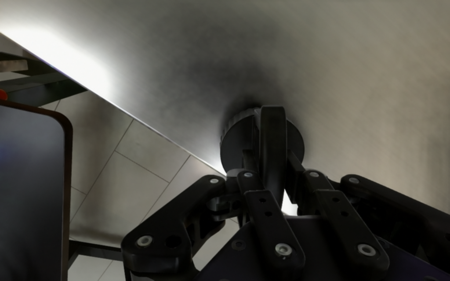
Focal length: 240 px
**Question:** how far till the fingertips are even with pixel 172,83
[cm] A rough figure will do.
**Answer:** approximately 4cm

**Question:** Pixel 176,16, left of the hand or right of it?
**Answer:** left

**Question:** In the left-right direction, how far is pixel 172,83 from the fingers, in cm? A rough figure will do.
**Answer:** left 7cm

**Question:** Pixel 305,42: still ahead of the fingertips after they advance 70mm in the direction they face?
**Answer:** no

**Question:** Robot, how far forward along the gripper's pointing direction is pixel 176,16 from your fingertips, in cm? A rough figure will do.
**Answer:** approximately 4cm

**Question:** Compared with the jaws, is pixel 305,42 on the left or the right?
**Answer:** right

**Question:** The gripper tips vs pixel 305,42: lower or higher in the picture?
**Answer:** lower

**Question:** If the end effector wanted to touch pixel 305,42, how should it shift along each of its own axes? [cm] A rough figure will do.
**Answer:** right 3cm, up 8cm, forward 4cm

